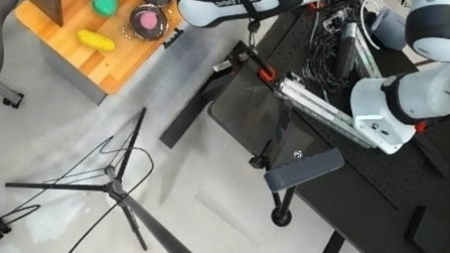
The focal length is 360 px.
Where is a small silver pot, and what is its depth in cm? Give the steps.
Location: (159, 13)
Edges: (129, 19), (168, 25)
Size in the image = sqrt((168 - 129)^2 + (25 - 19)^2) = 39 px
Physical size: about 10.0 cm
Depth = focal length * physical size / size in the image = 360 * 10.0 / 39 = 92.3 cm
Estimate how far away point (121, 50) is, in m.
0.928
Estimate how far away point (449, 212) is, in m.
1.170
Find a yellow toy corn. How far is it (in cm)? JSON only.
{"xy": [91, 39], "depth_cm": 87.0}
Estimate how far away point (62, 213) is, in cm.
134.1
